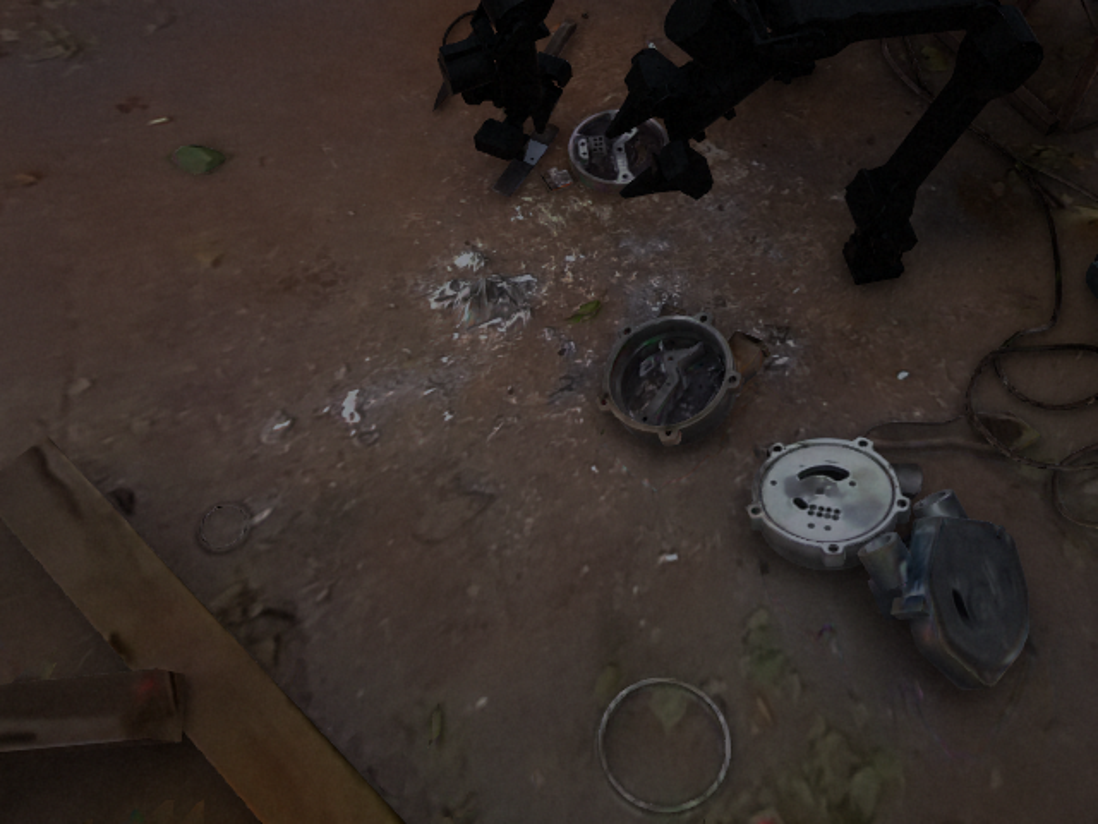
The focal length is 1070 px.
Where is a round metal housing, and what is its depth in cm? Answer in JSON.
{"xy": [652, 380], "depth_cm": 138.8}
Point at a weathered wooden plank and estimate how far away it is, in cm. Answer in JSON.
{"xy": [129, 716], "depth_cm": 108.2}
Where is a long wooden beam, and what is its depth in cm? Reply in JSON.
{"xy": [150, 622], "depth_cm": 119.2}
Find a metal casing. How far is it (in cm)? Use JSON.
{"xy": [956, 599], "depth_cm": 113.2}
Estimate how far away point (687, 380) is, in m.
1.37
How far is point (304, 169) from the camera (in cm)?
162.8
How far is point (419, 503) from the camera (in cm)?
133.4
